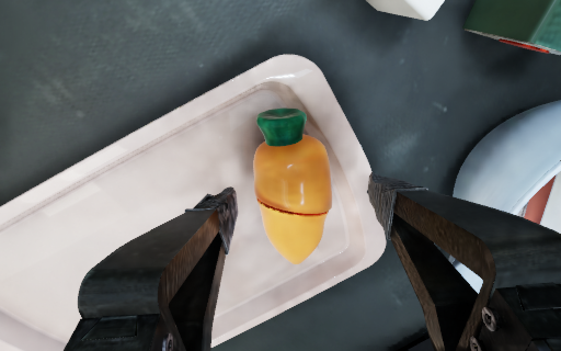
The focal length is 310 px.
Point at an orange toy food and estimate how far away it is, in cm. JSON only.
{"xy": [284, 171], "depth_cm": 12.4}
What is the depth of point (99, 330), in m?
0.07
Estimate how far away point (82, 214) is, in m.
0.15
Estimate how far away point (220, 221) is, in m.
0.12
